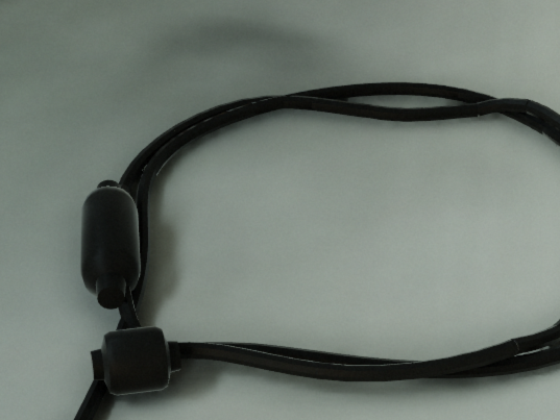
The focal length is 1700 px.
Operator: Tell me how far into the scene the coiled black cable near (120, 240) sits, measured from the camera. Give it in cm.
Robot: 39.4
Operator: What's the distance from my viewpoint to the point at (308, 282), in cm?
Robot: 40.4
Operator: the depth at the point at (196, 330), in cm?
Robot: 38.8
Operator: Does the point at (452, 351) appear closer to the camera than the point at (183, 34) in this picture?
Robot: yes
Operator: What's the distance from my viewpoint to the point at (362, 395), in cm?
Robot: 36.9
Operator: Range to the point at (130, 376), in cm?
Robot: 36.0
Operator: What's the spatial distance between the point at (130, 376) and the coiled black cable near (120, 240), in cm?
Robot: 4.5
Operator: What's the camera's distance to the point at (101, 125), in cm?
Robot: 46.6
